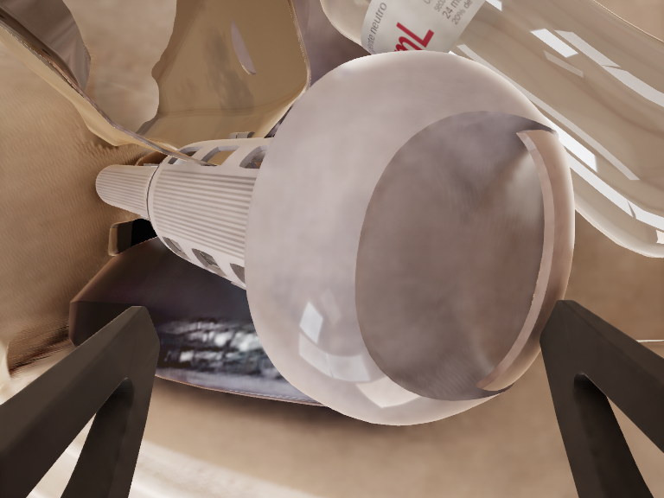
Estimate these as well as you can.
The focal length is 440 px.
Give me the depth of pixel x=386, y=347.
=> The camera's distance to pixel x=386, y=347 comes out to 98 millimetres.
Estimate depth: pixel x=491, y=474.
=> The camera sees pixel x=491, y=474 at a depth of 138 millimetres.
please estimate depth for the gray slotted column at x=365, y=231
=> Along the camera's viewing axis, the gray slotted column at x=365, y=231 is 89 millimetres out.
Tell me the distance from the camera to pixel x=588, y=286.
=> Pixel x=588, y=286 lies at roughly 213 millimetres from the camera.
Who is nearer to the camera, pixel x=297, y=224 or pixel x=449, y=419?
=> For pixel x=297, y=224 versus pixel x=449, y=419, closer to the camera is pixel x=297, y=224.
